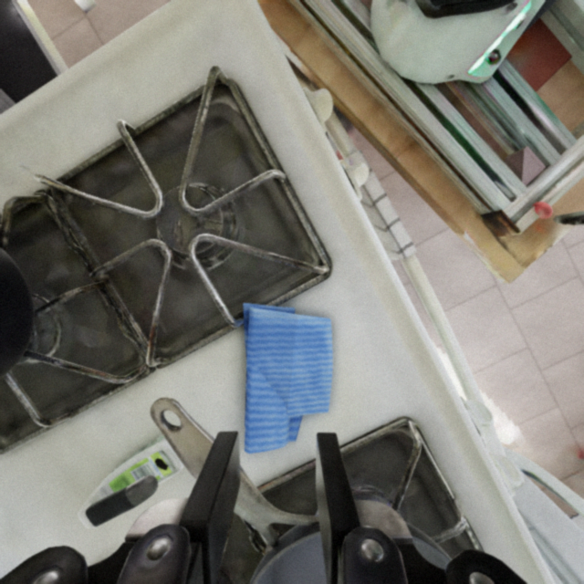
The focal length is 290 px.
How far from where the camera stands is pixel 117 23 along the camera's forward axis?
1.105 m

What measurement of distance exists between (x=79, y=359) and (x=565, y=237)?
1608 millimetres

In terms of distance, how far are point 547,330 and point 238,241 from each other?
145.4 cm

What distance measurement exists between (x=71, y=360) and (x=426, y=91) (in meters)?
0.522

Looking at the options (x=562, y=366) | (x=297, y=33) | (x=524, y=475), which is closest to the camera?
(x=297, y=33)

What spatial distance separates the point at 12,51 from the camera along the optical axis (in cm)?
43.1

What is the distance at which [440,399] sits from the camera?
0.973 feet

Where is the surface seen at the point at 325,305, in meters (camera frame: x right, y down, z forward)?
(0.035, 0.014, 0.300)

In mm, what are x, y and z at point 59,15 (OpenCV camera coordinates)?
(-902, -1072, 1108)

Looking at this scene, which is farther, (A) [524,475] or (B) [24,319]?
(A) [524,475]

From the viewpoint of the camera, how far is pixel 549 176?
34.3 centimetres

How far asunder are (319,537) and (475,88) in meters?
0.527

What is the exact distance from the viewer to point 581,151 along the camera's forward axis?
339mm

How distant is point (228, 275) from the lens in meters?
0.317

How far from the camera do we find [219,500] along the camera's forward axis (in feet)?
0.248

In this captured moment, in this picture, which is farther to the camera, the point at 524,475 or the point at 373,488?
the point at 524,475

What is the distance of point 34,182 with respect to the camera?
0.293m
